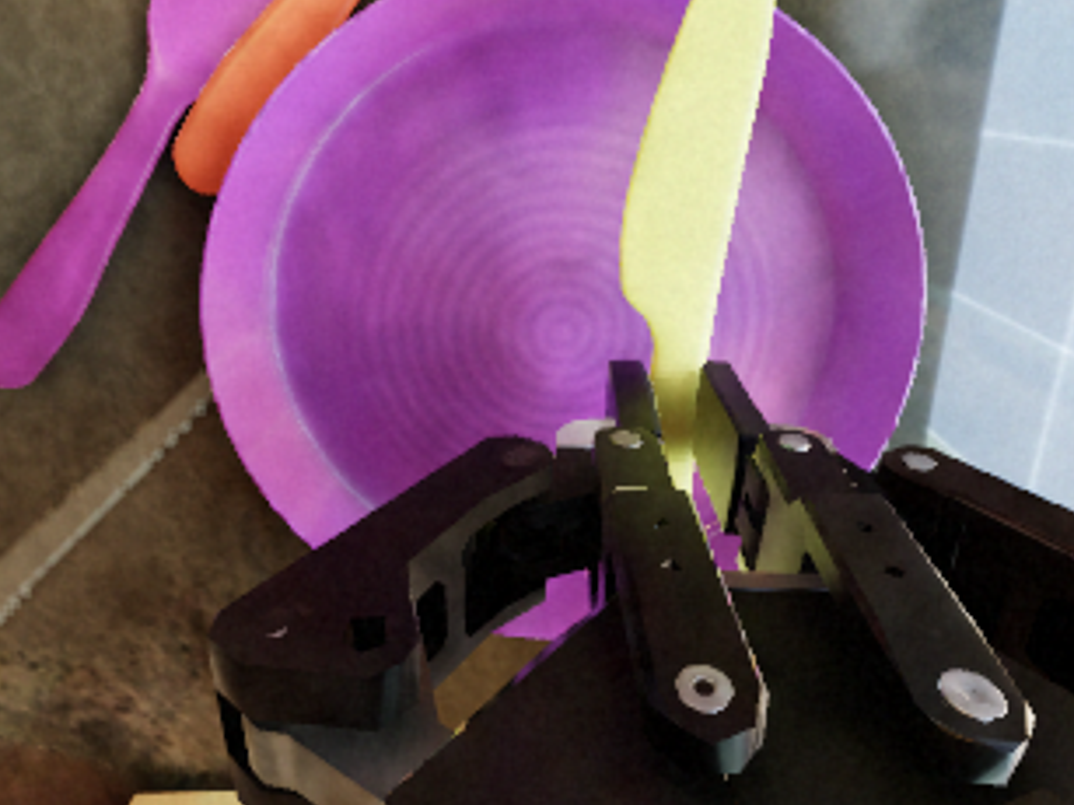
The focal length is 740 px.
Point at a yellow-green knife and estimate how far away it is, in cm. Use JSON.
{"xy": [718, 40], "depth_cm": 13.7}
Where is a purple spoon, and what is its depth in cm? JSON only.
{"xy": [22, 330], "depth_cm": 20.5}
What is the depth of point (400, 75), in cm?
18.4
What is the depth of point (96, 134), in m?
0.191
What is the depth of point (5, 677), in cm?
26.0
